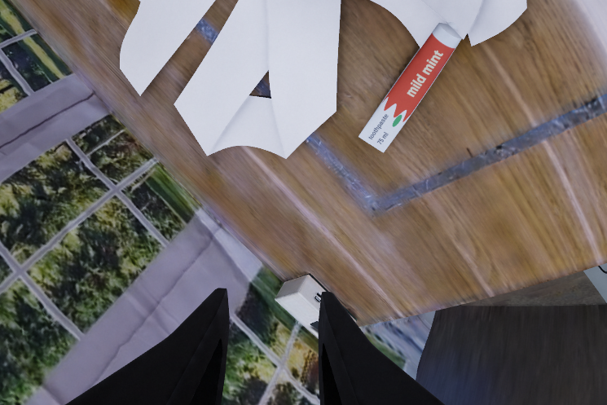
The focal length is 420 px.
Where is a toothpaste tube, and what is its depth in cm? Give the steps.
Pixel: (391, 121)
Edges: (398, 77), (424, 95)
Size in pixels = √((424 − 398)² + (95 − 77)²) = 32 px
True size ≈ 3.3 cm
Depth = focal length × true size ÷ size in pixels = 420 × 3.3 ÷ 32 = 43.3 cm
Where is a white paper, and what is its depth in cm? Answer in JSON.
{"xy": [294, 11], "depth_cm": 40.6}
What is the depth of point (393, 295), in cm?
66.0
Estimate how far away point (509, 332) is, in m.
1.610
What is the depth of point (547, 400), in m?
1.284
